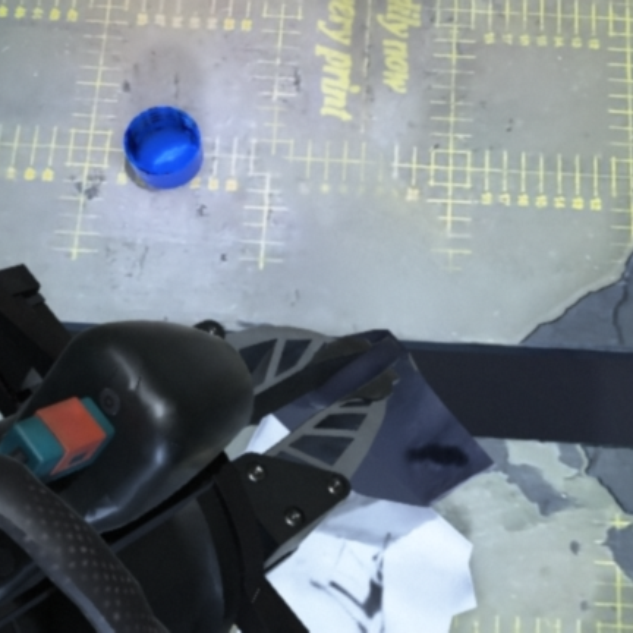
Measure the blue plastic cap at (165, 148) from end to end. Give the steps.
Physical size: about 4.4 cm
Edges: (146, 110), (183, 184)
Size in pixels = sqrt((183 - 146)^2 + (184 - 110)^2) = 83 px
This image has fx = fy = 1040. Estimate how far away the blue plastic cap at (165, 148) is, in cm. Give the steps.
Depth = focal length * physical size / size in pixels = 1040 * 4.4 / 83 = 55.1 cm
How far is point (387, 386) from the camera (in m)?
0.327
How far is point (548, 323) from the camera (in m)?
0.554
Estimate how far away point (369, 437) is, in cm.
30.3
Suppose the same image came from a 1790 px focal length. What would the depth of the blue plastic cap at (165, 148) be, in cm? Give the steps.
Depth = focal length * physical size / size in pixels = 1790 * 4.4 / 83 = 94.9 cm
